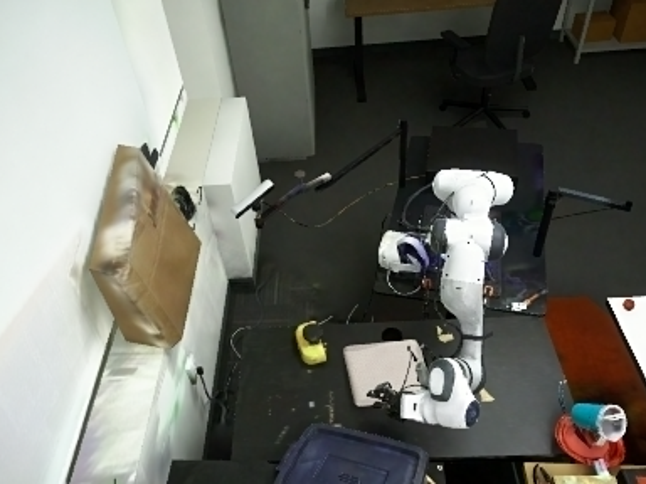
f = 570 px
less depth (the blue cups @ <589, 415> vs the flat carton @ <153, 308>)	The blue cups
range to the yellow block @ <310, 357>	1.89 m
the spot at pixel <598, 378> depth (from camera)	2.62 m
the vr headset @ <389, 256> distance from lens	2.13 m
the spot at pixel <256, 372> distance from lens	1.91 m
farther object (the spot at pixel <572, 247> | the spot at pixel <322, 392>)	The spot at pixel <572, 247>
